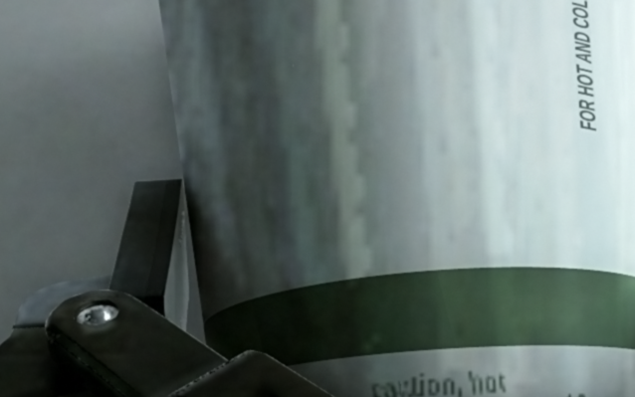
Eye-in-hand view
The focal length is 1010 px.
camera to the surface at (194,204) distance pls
Somewhere near 14.9 centimeters.
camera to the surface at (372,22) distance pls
Somewhere near 13.0 centimeters.
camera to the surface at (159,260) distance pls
Somewhere near 13.2 centimeters.
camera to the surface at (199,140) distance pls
Somewhere near 14.6 centimeters.
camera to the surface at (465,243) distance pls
Somewhere near 12.4 centimeters.
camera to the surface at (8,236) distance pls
Somewhere near 19.5 centimeters.
